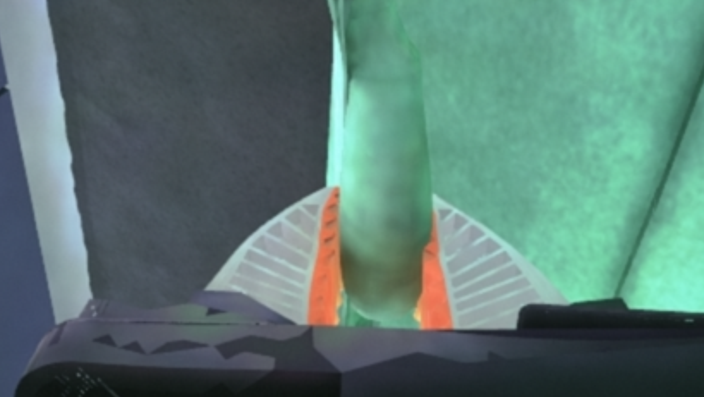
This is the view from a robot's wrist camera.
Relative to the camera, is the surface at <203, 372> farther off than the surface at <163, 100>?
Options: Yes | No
No
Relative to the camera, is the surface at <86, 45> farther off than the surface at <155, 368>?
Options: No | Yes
Yes
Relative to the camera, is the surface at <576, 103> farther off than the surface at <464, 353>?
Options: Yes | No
Yes
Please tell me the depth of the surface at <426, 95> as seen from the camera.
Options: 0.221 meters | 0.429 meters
0.221 meters
